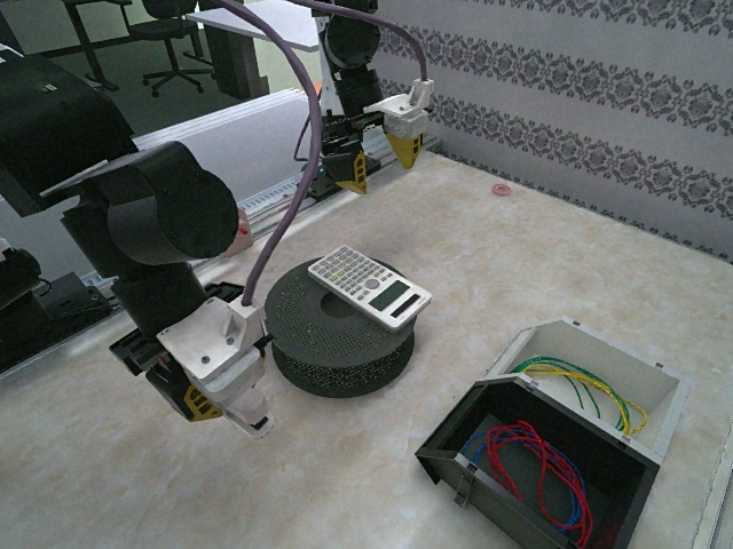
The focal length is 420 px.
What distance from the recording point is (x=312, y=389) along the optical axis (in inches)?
20.50

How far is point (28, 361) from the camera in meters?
0.563

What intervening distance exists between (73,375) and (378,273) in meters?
0.420

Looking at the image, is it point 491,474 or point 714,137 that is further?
point 714,137

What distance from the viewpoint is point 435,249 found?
0.731m

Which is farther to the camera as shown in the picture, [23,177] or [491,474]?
[491,474]

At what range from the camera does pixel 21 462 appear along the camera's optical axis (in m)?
0.461

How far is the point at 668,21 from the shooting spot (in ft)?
2.170

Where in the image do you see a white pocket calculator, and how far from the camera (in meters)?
(339, 273), 0.565 meters

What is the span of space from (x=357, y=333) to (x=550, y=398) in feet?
0.722

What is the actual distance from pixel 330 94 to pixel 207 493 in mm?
657

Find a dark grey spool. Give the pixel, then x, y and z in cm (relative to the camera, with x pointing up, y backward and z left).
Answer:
(340, 350), at (-8.9, -48.6, 3.0)

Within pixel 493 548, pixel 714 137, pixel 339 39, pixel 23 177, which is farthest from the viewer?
pixel 714 137

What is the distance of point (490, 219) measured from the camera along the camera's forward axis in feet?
2.623

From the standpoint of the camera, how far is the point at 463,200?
84.9 cm

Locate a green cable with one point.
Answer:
[548, 358]

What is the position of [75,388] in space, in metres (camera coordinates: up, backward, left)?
(-0.145, -0.531, 0.370)

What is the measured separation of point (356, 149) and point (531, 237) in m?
0.400

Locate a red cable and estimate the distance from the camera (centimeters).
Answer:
[565, 470], 43.1 centimeters

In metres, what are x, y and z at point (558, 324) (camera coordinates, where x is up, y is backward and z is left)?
(-0.061, -0.510, -0.234)

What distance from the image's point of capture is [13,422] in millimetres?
497
